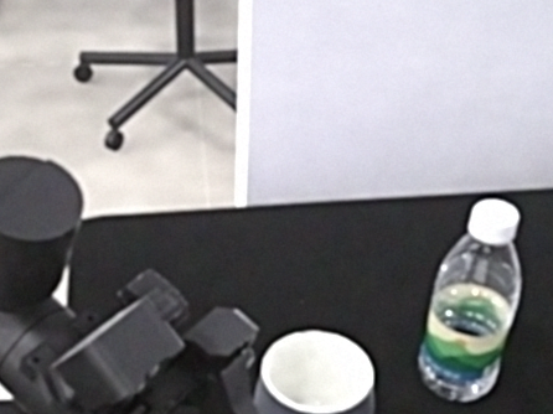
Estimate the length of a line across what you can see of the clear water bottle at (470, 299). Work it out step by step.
Actual size: about 6.0 cm
Opposite edges: (434, 290), (514, 310)
Apparent size = sqrt((514 - 434)^2 + (310 - 290)^2) = 82 px
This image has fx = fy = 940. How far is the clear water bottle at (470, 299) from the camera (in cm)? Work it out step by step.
Depth = focal length * actual size / apparent size = 940 * 6.0 / 82 = 68.8 cm
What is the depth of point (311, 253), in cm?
92.5
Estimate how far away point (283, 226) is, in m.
0.958
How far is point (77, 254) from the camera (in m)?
0.941
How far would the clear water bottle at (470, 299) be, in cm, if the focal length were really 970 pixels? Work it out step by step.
Depth = focal length * actual size / apparent size = 970 * 6.0 / 82 = 71.0 cm
